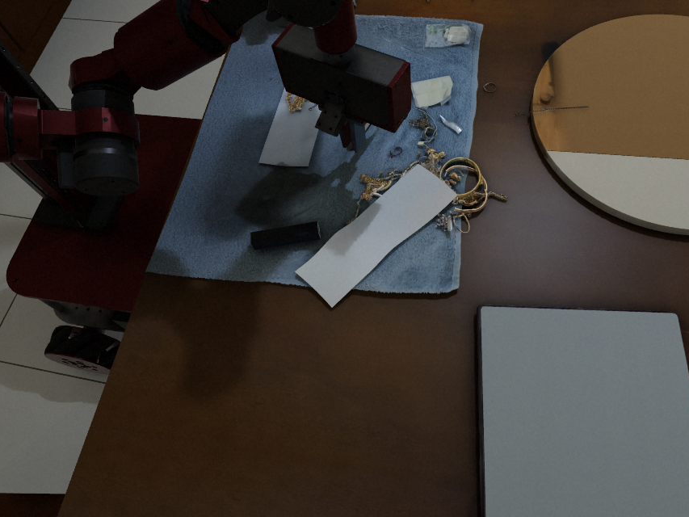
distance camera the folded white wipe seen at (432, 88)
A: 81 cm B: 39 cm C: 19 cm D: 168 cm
A
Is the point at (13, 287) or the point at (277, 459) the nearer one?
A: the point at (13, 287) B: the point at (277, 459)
B
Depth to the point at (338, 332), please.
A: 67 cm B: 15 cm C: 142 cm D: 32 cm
A
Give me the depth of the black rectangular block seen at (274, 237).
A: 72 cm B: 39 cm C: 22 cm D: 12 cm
A
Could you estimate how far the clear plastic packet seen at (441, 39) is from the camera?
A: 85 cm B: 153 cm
A
